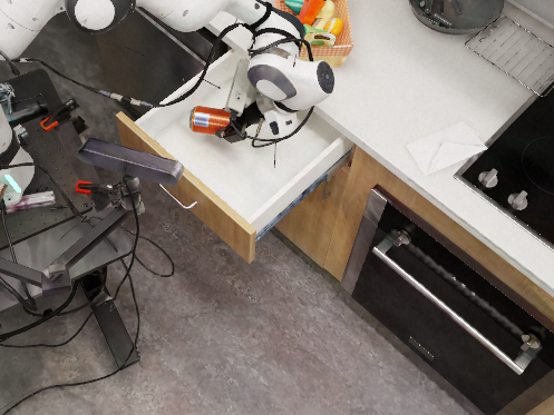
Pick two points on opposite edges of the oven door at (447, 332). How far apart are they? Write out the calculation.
True span ≈ 60.0 cm
Opposite edges: (350, 253), (536, 406)
Span in pixels = √((536 − 350)² + (406 − 253)²) = 241 px
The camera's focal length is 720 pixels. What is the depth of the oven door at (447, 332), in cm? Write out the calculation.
Depth = focal length × true span ÷ span in pixels = 720 × 60.0 ÷ 241 = 179.3 cm
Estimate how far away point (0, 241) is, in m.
1.625
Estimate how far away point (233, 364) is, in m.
2.241
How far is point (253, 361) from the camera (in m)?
2.247
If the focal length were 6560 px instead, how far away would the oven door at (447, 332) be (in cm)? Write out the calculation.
Depth = focal length × true span ÷ span in pixels = 6560 × 60.0 ÷ 241 = 1633.2 cm
